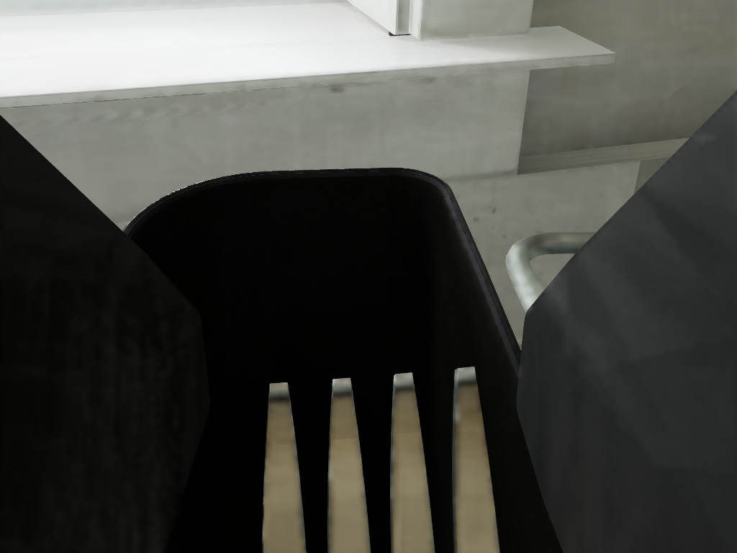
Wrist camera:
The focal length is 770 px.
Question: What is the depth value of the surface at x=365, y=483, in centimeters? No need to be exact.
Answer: 19 cm.

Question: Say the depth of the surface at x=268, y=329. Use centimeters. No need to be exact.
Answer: 17 cm.

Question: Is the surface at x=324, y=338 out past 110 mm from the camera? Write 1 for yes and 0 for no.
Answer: 1

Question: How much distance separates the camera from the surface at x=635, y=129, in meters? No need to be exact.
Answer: 0.41 m.

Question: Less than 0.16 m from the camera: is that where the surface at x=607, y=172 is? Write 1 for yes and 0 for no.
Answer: 0

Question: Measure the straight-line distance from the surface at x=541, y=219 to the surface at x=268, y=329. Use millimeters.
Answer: 253 mm.

